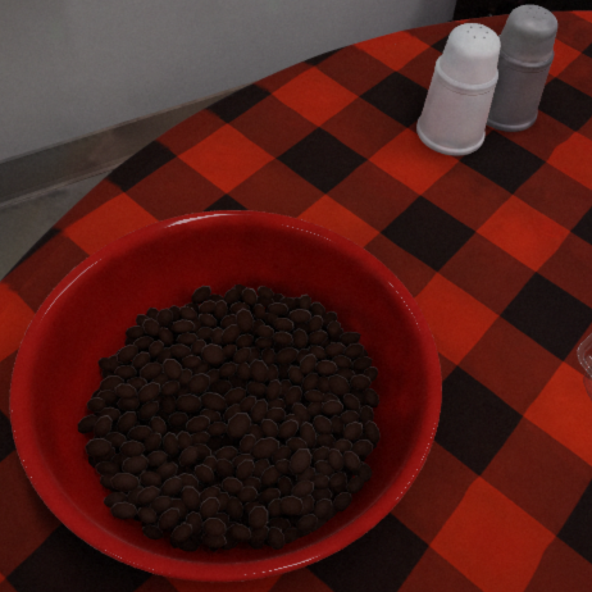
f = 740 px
Let me know the depth of the red bowl seen at (187,260). [centimetres] Approximately 34.6 centimeters.
Determine whether the surface at (50,538) or the surface at (46,217) is closer to the camera. The surface at (50,538).
Which is the far one, the surface at (40,345) or the surface at (244,254)? The surface at (244,254).
